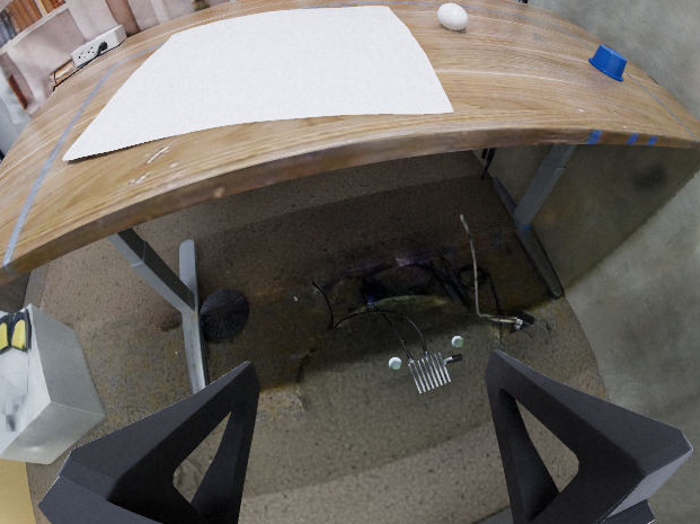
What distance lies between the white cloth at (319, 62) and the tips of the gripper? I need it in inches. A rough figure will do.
~13 inches
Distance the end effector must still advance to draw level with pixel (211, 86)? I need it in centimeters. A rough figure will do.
~25 centimeters
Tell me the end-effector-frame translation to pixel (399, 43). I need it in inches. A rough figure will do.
right by 2 inches, up by 8 inches, forward by 13 inches
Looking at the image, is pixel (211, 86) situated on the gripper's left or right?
left
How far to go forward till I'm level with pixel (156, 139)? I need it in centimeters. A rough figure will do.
~17 centimeters
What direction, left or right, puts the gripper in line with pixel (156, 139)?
left
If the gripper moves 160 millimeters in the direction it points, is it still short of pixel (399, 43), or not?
yes
